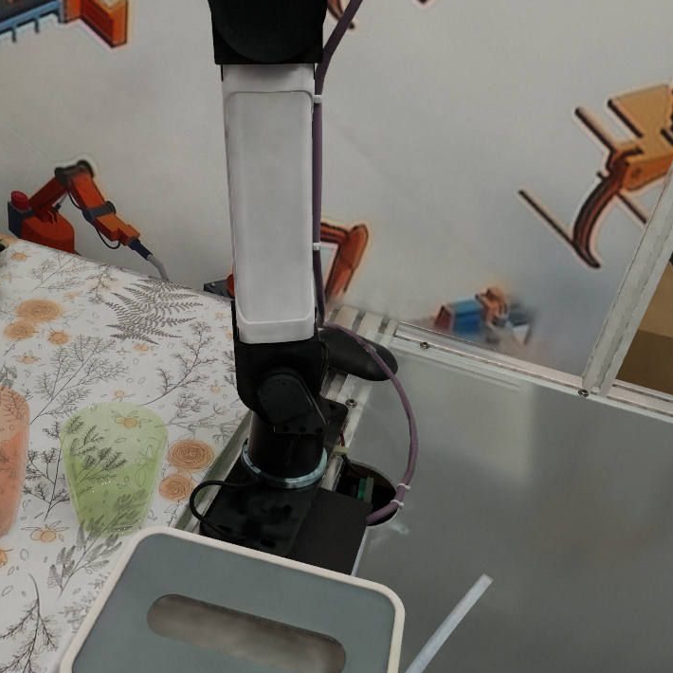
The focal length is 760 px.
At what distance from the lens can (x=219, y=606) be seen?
460 millimetres

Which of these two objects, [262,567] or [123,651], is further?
[262,567]

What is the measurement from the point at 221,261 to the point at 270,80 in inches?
20.21

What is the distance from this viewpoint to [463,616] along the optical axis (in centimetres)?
56.1

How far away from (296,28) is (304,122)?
0.063 meters

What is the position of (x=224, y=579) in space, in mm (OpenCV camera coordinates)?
(-70, 152, 476)

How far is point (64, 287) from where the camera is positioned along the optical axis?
84.4 centimetres

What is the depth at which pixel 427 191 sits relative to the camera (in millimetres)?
829

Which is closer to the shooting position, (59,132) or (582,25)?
(582,25)

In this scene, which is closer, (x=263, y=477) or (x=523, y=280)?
(x=263, y=477)

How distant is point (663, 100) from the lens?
2.382 feet

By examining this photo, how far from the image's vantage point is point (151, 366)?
752mm

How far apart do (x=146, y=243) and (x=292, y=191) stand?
20.11 inches

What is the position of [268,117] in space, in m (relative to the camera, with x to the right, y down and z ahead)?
(-0.041, -0.132, 0.456)

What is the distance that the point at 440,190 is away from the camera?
82.5cm

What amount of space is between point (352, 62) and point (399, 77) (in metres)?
0.052

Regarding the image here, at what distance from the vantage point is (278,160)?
1.559 feet
